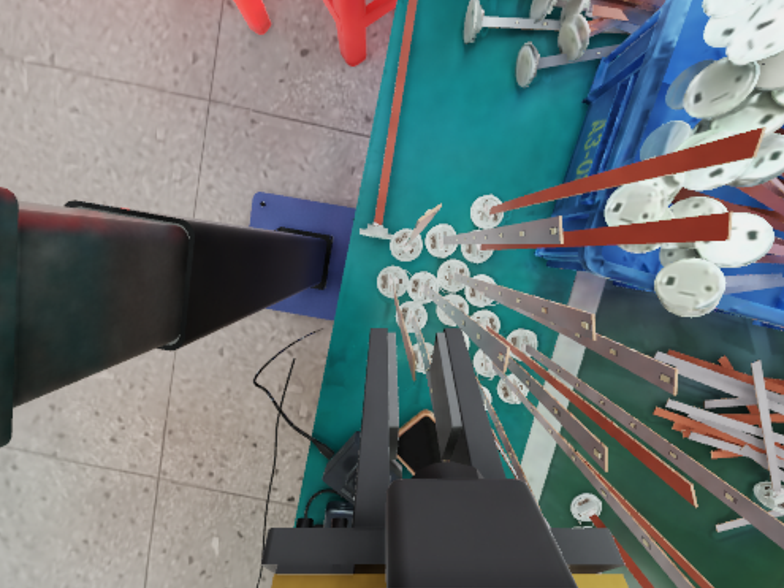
Operator: Along the line the hand is pointing, how far ahead of the fingertips does the spot at pixel (563, 389) lie? Answer in a sentence.
Robot: The spot at pixel (563, 389) lies ahead of the gripper tips, along the gripper axis, by 0.039 m.
Operator: Along the approach direction, how far is the spot at pixel (34, 214) past the fingertips? Answer in a sentence.
Robot: To be level with the spot at pixel (34, 214), the gripper must still advance 0.120 m.
Operator: Sideways, where's the spot at pixel (34, 214) compared to the fingertips? Answer in a sentence.
Robot: The TCP must translate sideways to align with the spot at pixel (34, 214), by 0.260 m left.
Operator: What side-to-side motion aligns the claw with the spot at pixel (563, 389)? Answer in a sentence.
Robot: Taken left-right from the claw, the spot at pixel (563, 389) is located 0.116 m right.
Operator: How far are the gripper fingertips from the spot at pixel (721, 7)? Answer in a sentence.
Robot: The separation between the fingertips and the spot at pixel (721, 7) measures 0.342 m.
